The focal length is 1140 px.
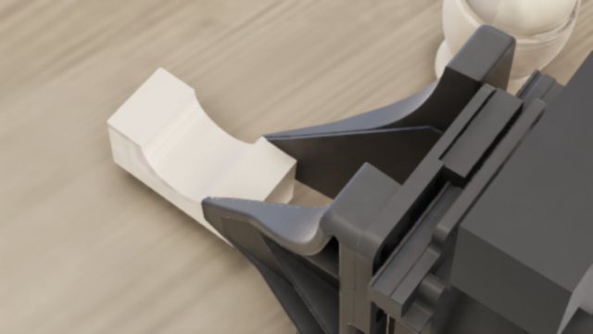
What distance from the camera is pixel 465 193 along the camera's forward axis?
0.921 feet

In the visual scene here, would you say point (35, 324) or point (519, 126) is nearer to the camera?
point (519, 126)

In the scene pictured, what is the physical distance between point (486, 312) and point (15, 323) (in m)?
0.18

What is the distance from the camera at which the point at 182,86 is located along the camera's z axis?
1.323 feet

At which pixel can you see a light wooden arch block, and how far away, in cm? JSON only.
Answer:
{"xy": [186, 161], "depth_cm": 40.4}

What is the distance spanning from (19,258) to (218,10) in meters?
0.13

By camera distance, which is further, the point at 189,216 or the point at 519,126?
the point at 189,216

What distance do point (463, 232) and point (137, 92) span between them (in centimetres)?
20.3

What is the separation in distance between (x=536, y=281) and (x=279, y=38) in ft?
0.85

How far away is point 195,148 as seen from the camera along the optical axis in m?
0.41

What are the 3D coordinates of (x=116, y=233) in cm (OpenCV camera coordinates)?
(-6.7, 2.5, 42.0)

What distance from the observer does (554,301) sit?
0.22 meters

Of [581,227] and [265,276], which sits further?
[265,276]

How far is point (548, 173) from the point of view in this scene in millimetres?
228

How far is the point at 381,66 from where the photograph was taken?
0.46 m

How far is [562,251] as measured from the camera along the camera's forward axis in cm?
21.8

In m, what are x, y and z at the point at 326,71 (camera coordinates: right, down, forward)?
(0.012, -0.038, 0.456)

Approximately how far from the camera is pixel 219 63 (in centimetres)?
45.6
